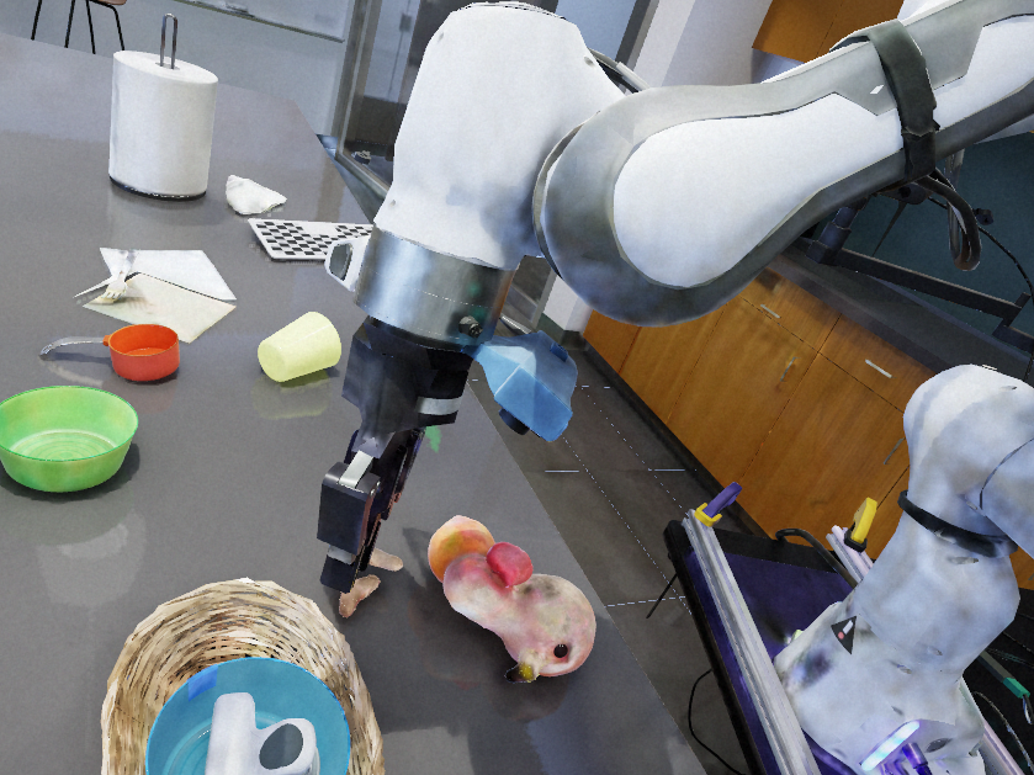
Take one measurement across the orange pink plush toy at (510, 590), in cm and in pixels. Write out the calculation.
Physical size ≈ 16.9 cm
Endpoints: (455, 516), (570, 671)
Apparent size = √((570 - 455)² + (671 - 516)²) = 193 px
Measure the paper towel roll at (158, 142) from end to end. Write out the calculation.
Physical size ≈ 25.5 cm
Endpoints: (153, 194), (167, 56)
Apparent size = √((167 - 153)² + (194 - 56)²) = 139 px
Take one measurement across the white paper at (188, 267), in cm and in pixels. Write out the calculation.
Physical size ≈ 13.4 cm
Endpoints: (139, 251), (222, 279)
Apparent size = √((222 - 139)² + (279 - 251)²) = 88 px
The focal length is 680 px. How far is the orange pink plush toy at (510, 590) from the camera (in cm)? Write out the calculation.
Depth = focal length × physical size / apparent size = 680 × 16.9 / 193 = 59.5 cm
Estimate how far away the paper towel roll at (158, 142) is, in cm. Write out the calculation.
Depth = focal length × physical size / apparent size = 680 × 25.5 / 139 = 124.7 cm
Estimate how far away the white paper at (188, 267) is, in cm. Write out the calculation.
Depth = focal length × physical size / apparent size = 680 × 13.4 / 88 = 103.5 cm
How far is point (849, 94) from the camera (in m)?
0.281
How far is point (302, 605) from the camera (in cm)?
52.0
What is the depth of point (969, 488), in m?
0.596
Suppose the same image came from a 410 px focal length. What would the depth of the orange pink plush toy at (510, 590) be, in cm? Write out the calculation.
Depth = focal length × physical size / apparent size = 410 × 16.9 / 193 = 35.9 cm
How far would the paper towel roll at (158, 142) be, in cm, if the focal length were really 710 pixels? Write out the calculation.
Depth = focal length × physical size / apparent size = 710 × 25.5 / 139 = 130.3 cm
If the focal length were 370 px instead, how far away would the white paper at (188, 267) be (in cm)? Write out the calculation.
Depth = focal length × physical size / apparent size = 370 × 13.4 / 88 = 56.3 cm
